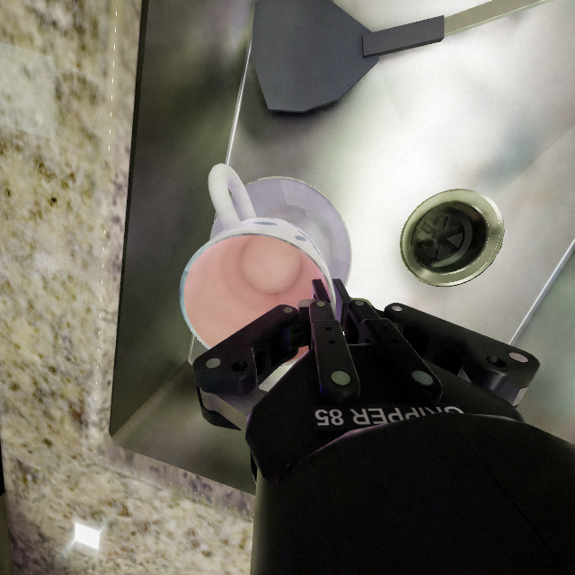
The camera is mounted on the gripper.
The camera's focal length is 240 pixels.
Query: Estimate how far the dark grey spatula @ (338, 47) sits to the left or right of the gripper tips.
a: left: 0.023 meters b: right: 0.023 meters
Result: b
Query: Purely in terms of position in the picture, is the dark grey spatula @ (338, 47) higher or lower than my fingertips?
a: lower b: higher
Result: b
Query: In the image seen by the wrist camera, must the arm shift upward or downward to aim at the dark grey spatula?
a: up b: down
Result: a
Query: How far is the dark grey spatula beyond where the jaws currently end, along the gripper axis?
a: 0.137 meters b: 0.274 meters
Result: a
